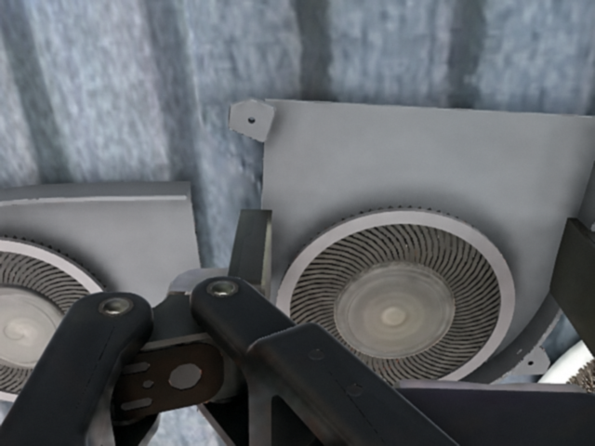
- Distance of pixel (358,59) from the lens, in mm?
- Close to 154 mm.
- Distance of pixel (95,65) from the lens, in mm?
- Close to 155 mm.
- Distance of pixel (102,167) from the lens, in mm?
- Close to 169 mm.
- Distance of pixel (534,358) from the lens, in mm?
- Close to 177 mm.
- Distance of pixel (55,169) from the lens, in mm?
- Close to 170 mm.
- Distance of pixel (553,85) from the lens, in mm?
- Close to 157 mm.
